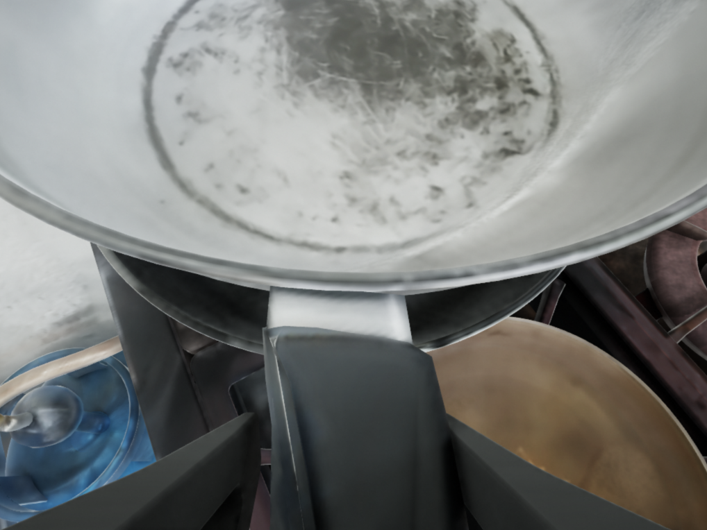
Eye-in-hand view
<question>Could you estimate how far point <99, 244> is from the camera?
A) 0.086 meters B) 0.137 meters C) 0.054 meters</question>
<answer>A) 0.086 meters</answer>
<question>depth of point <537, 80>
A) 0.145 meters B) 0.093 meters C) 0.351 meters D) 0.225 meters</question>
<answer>D) 0.225 meters</answer>
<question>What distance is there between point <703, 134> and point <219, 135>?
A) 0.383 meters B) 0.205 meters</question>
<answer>B) 0.205 meters</answer>
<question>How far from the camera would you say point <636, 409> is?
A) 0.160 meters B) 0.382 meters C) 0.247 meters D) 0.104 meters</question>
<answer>C) 0.247 meters</answer>
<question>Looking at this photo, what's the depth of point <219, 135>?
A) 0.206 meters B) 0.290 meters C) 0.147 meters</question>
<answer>A) 0.206 meters</answer>
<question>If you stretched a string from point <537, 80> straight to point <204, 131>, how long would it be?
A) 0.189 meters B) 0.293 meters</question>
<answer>A) 0.189 meters</answer>
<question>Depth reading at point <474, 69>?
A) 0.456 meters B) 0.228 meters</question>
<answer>B) 0.228 meters</answer>
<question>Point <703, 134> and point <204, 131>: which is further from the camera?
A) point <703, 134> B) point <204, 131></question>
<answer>B) point <204, 131></answer>
